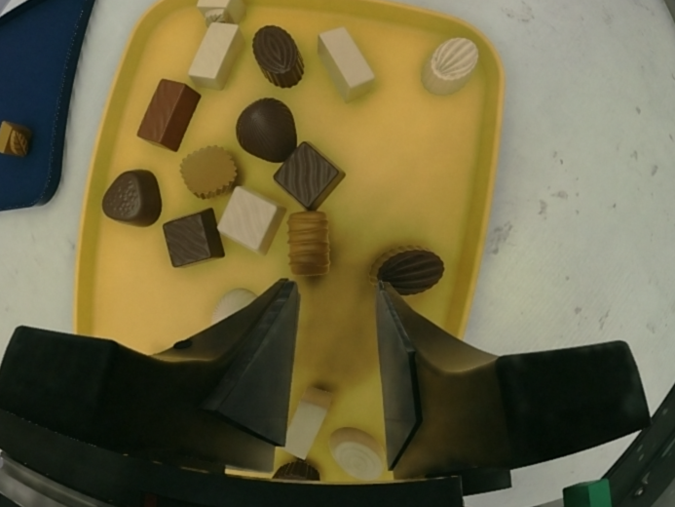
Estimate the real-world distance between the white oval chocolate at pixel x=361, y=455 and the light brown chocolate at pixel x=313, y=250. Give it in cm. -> 11.6 centimeters
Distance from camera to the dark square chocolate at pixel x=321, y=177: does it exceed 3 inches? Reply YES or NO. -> YES
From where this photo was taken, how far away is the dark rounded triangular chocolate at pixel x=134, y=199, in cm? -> 15.7 centimeters
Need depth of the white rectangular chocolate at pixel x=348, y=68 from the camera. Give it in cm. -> 14.9 centimeters
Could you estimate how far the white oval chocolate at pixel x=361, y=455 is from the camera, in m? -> 0.169 meters
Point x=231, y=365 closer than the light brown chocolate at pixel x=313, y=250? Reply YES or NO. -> YES
